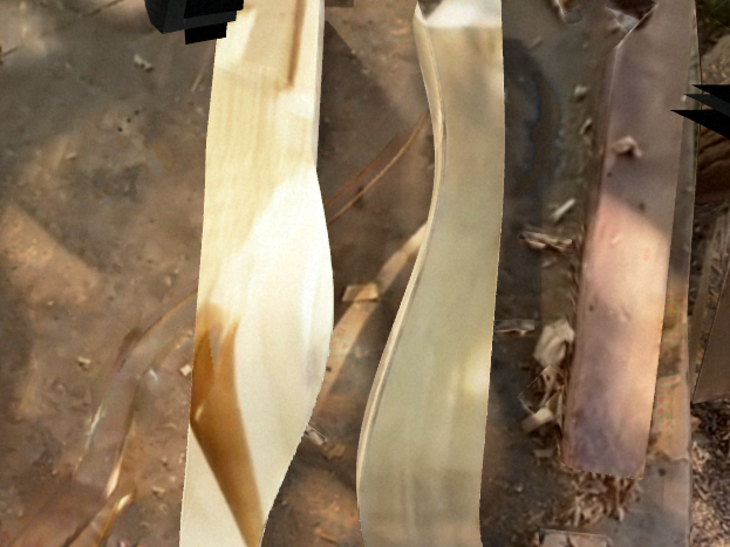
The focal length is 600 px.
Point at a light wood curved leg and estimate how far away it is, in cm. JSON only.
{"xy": [423, 486], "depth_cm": 26.4}
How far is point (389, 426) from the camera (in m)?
0.267
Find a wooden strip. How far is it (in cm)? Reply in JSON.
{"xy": [600, 421], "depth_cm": 31.5}
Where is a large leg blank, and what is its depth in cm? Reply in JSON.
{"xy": [258, 299], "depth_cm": 26.7}
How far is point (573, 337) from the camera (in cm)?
32.5
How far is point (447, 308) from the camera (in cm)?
29.0
